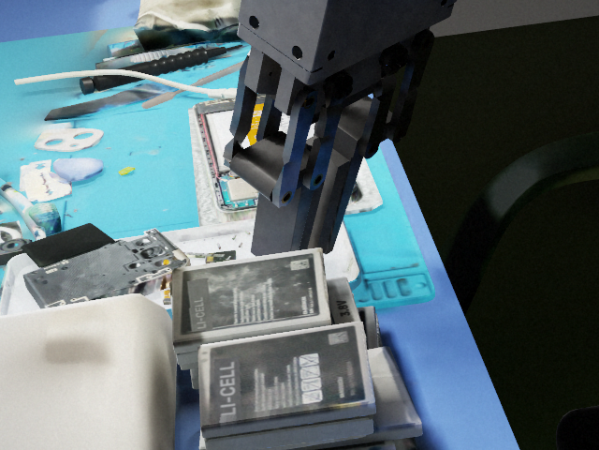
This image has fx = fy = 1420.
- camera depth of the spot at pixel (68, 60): 0.978 metres
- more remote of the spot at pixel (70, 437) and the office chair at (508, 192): the office chair at (508, 192)
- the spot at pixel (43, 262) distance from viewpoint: 0.681 metres
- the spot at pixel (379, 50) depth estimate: 0.558 metres
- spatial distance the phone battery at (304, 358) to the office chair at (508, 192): 0.609 metres
